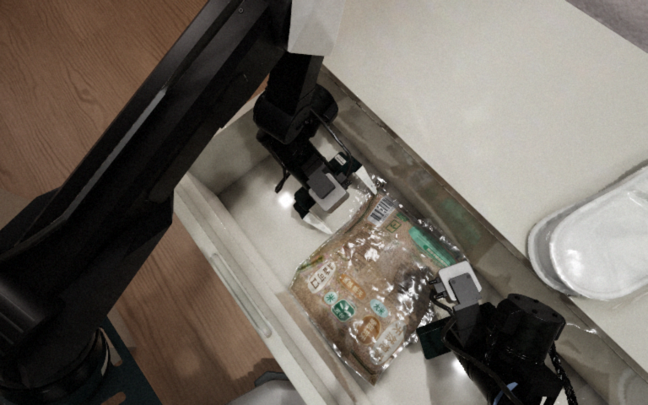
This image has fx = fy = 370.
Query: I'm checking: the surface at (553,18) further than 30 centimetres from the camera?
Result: Yes
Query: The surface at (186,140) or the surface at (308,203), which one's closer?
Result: The surface at (186,140)
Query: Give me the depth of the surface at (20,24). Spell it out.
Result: One hundred fifty-one centimetres
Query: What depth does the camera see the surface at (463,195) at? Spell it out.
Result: Forty-four centimetres
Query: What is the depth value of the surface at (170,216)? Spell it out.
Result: Thirty centimetres
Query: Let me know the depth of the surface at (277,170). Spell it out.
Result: Seventy-one centimetres
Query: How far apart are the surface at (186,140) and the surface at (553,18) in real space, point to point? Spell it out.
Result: Fifty-three centimetres
